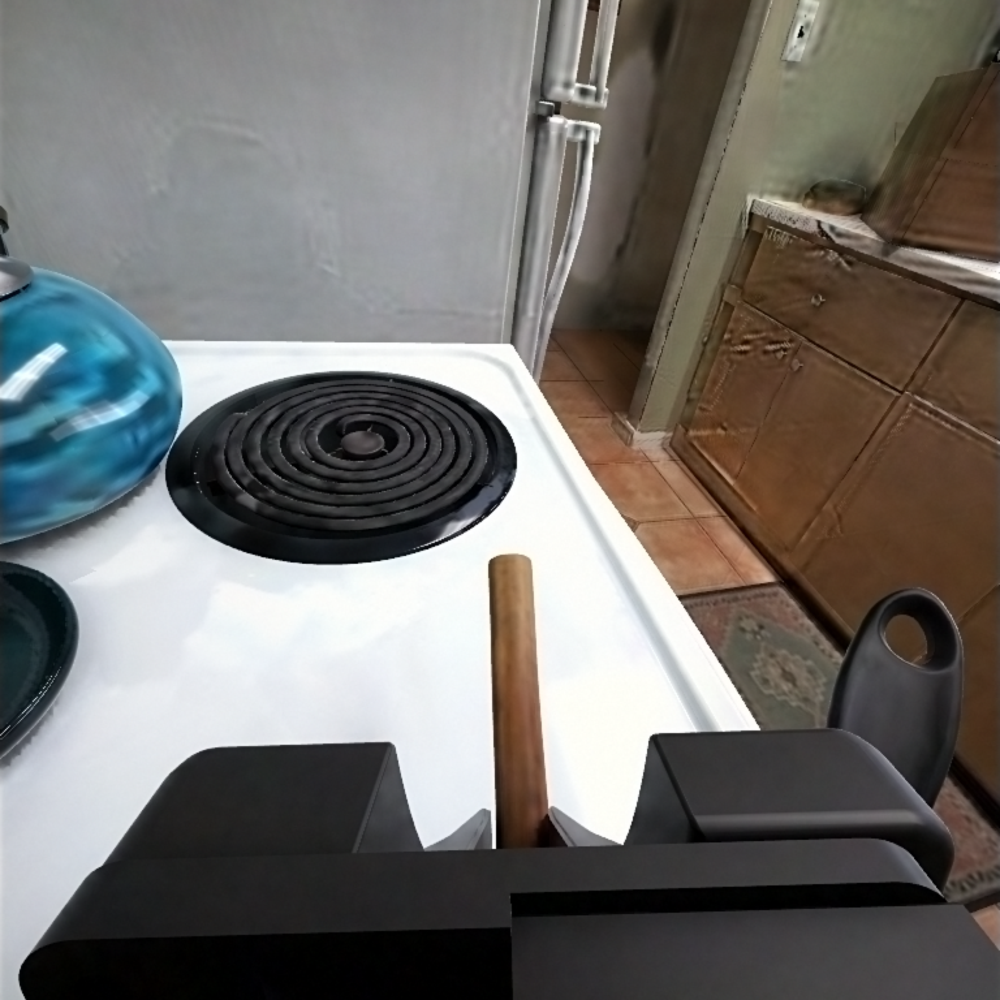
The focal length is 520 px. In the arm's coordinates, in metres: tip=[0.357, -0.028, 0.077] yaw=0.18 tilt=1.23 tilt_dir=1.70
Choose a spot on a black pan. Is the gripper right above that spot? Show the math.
Black pan: at (930, 694)
Spot straight below the gripper: (491, 899)
Gap right in the image ≈ 0.130 m
Gap up in the image ≈ 0.030 m
Image right, in the arm's axes = (cos(yaw), sin(yaw)) = (cos(0.18), sin(0.18)) = (0.984, 0.179)
Image up, in the arm's axes = (-sin(yaw), cos(yaw)) = (-0.179, 0.984)
Move = gap right · image right + gap up · image up = 0.130 · (0.984, 0.179) + 0.030 · (-0.179, 0.984) = (0.123, 0.053) m
New position = tip + move = (0.357, -0.028) + (0.123, 0.053) = (0.480, 0.025) m
Distance to move = √(0.123² + 0.053²) = 0.134 m
Lined up (within 0.02 m)? 0.134 ≥ 0.02, so no
